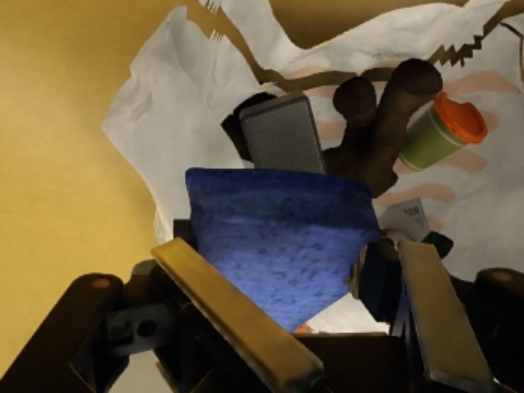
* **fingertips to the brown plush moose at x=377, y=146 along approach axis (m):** 0.182
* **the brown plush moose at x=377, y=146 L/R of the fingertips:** right
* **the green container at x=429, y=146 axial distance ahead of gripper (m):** 0.188
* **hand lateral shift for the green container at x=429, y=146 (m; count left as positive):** -0.168
